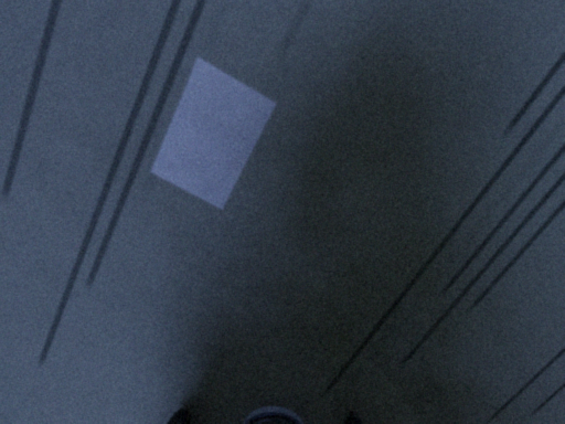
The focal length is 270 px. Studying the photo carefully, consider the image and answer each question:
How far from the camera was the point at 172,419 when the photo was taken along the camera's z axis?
78mm

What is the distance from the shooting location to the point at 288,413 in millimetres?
82

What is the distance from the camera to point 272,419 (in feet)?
0.264

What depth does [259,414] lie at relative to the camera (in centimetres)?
8.1

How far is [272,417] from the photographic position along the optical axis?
81mm

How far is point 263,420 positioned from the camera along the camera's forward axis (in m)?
0.081

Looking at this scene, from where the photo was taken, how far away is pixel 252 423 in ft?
0.268

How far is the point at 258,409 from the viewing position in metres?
0.083

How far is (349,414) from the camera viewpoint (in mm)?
83
